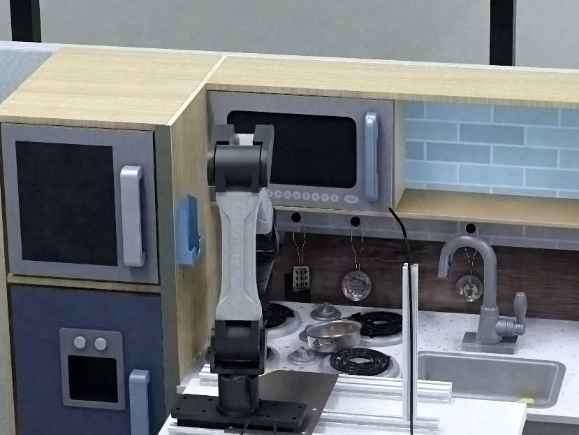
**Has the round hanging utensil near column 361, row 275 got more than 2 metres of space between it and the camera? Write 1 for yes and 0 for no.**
1

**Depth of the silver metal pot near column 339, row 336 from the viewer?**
3.96 metres

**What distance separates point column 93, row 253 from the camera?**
3.85 metres

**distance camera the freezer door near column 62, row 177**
3.81 metres

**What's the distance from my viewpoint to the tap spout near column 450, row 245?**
3.97 metres

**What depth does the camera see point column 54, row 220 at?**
3.84 metres

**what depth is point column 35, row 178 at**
3.82 metres

